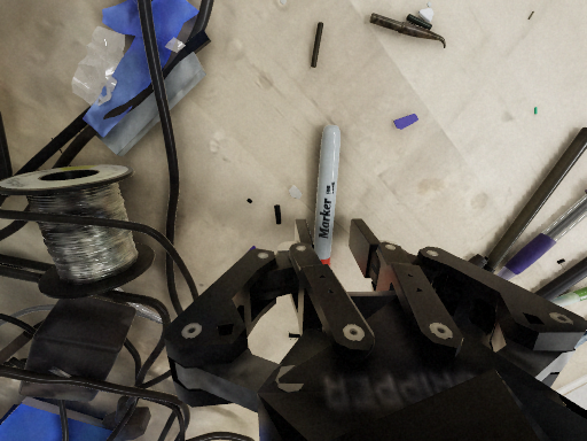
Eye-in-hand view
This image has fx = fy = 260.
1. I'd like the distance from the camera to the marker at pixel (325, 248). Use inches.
6.8 in.
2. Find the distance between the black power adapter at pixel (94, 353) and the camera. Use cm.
15.5 cm.
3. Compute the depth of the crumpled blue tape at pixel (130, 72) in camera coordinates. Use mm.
134 mm.
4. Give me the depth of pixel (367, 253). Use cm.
14.0 cm.
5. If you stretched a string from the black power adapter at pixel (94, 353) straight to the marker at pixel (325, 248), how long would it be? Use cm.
15.3 cm.
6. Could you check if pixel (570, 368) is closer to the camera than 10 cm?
No.
